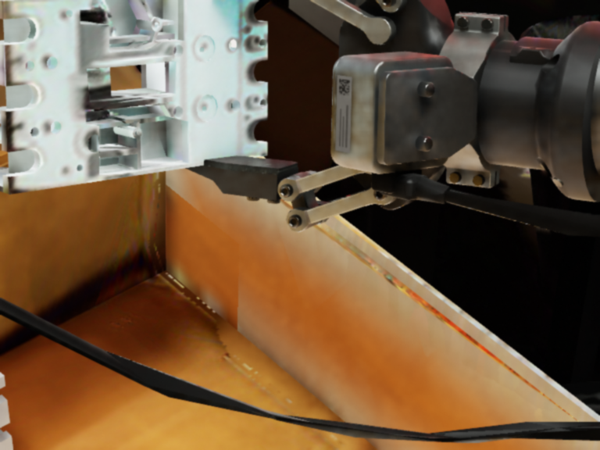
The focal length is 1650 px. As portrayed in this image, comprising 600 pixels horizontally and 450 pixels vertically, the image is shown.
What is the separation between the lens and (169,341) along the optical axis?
91.9 centimetres

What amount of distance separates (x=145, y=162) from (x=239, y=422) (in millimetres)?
219

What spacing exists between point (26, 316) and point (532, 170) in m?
1.29

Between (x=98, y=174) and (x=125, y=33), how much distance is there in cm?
6.2

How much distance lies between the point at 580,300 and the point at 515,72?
0.92 metres

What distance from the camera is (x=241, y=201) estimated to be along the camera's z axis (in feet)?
2.86

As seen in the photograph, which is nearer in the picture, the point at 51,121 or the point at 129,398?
the point at 51,121

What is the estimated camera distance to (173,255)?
953 mm

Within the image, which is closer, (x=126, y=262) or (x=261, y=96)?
(x=261, y=96)

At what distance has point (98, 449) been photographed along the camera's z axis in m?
0.85

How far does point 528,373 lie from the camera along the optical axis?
2.415ft

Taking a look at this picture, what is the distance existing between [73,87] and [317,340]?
25.9 cm

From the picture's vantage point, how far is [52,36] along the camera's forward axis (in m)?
0.64

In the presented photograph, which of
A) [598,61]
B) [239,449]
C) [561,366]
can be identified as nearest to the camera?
[598,61]

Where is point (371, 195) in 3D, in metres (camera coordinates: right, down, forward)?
(0.029, -0.012, 0.664)

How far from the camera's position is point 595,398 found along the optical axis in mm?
1472

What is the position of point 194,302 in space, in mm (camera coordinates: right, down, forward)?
(-61, 45, 945)

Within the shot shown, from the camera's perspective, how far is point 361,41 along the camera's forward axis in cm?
66.1

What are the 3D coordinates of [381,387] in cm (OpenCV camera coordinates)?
(4.1, 8.2, 83.4)

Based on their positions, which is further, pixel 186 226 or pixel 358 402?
pixel 186 226

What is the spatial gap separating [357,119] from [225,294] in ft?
1.11

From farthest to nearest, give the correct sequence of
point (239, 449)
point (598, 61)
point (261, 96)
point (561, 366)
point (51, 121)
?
1. point (561, 366)
2. point (239, 449)
3. point (261, 96)
4. point (51, 121)
5. point (598, 61)

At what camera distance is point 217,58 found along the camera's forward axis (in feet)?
2.30
